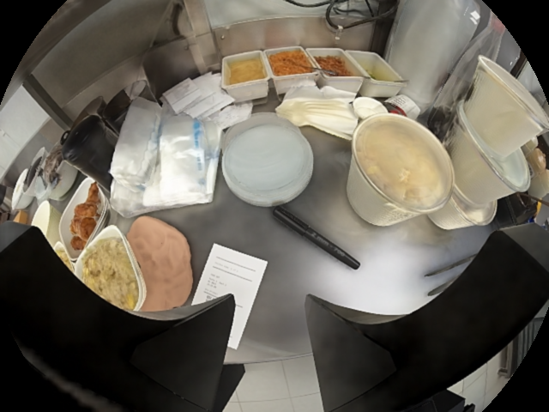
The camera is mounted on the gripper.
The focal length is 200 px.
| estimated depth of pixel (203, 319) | 63 millimeters |
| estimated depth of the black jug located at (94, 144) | 226 millimeters |
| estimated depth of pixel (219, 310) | 81 millimeters |
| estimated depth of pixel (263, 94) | 345 millimeters |
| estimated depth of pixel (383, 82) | 290 millimeters |
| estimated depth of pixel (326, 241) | 249 millimeters |
